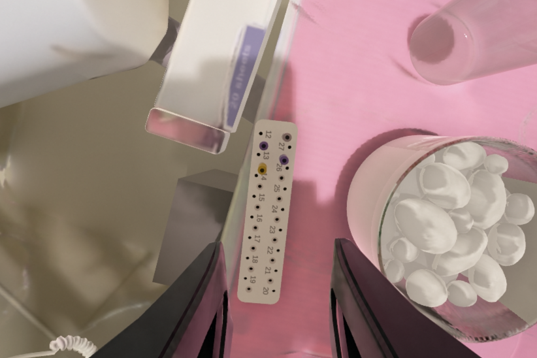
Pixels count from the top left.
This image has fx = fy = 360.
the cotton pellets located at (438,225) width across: 2 centimeters
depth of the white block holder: 16 centimeters
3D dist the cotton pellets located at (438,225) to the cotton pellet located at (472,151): 3 centimeters
